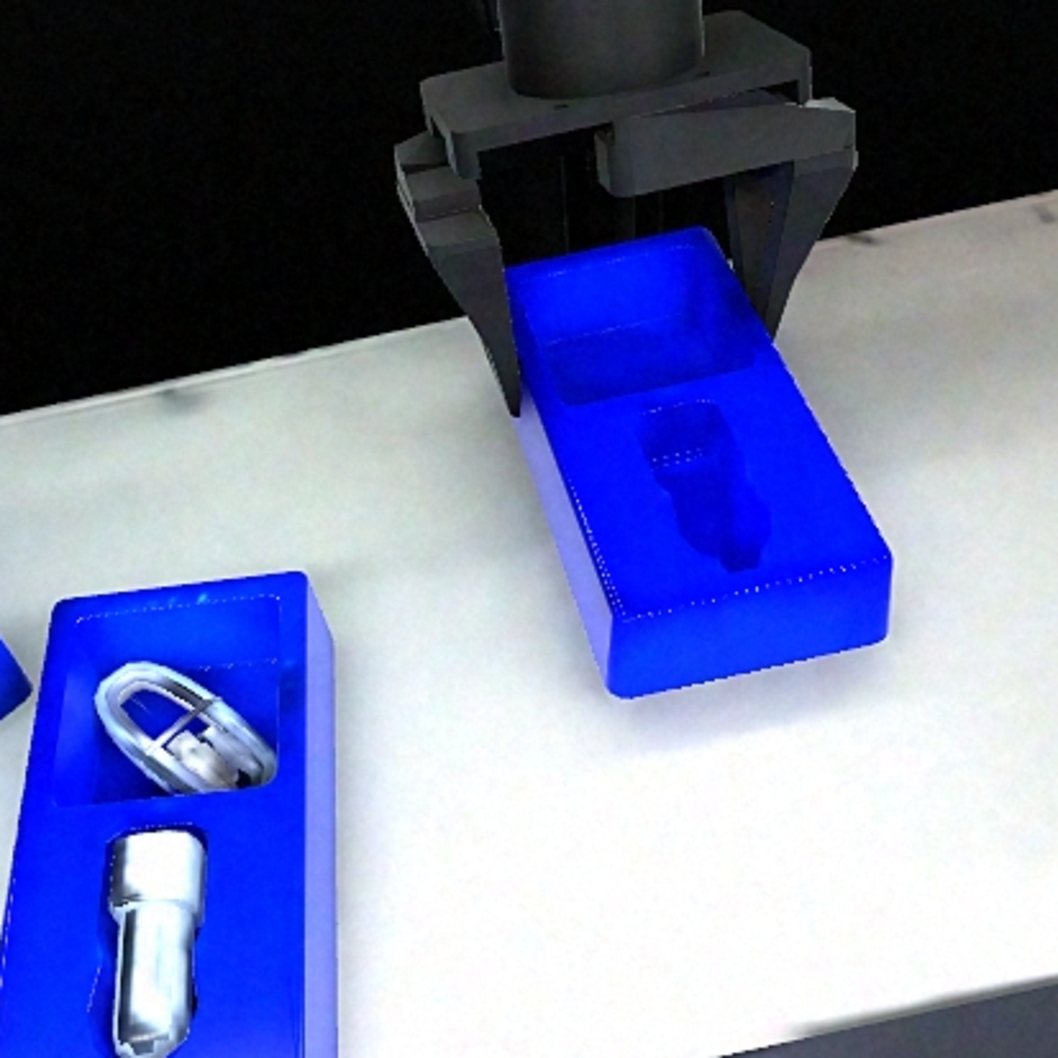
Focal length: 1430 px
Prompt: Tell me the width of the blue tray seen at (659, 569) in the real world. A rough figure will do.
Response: about 3 inches

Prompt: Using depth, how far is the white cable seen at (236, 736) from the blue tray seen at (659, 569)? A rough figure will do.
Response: about 5 inches

